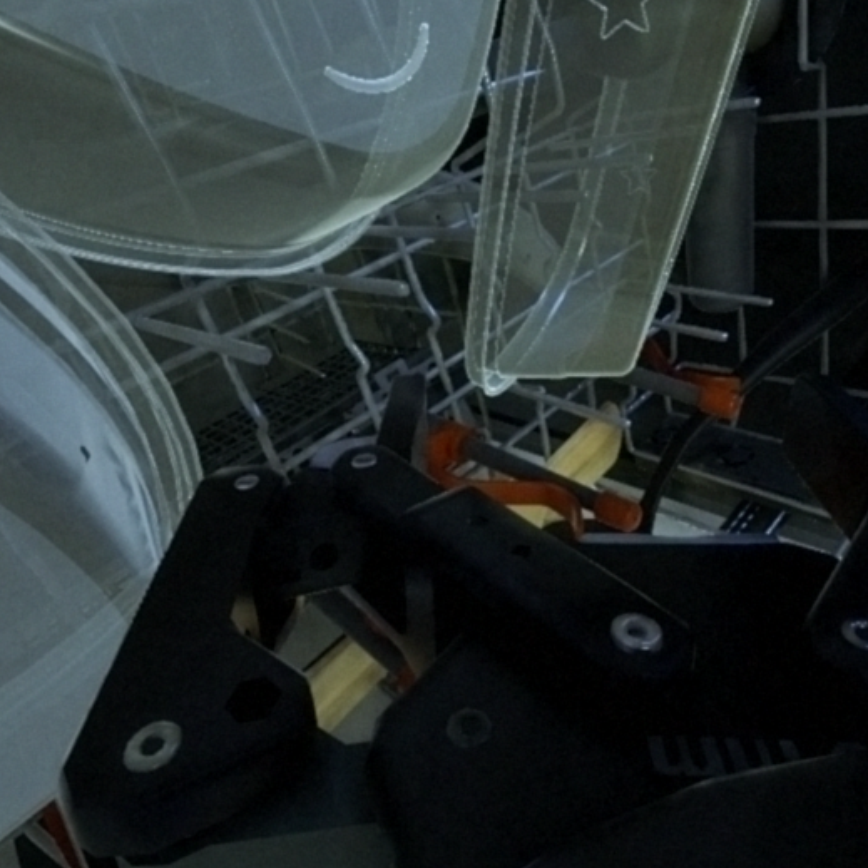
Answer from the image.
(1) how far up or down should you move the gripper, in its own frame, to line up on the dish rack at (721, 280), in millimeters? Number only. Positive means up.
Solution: -33
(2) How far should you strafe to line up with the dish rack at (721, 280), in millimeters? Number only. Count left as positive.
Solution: -107
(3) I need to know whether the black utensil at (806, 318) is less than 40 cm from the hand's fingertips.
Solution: Yep.
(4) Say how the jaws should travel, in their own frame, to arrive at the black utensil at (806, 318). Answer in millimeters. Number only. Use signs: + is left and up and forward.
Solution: -139, -41, 173
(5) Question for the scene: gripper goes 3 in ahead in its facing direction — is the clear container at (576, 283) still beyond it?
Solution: Nope.
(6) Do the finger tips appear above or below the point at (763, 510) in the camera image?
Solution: Above.
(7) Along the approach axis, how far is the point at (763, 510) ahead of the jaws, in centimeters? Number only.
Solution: 16.8
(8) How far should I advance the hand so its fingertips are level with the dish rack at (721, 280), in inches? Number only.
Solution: 8.6
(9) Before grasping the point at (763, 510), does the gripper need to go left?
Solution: Nope.
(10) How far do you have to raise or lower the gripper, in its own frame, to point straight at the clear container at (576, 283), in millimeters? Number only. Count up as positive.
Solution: 14
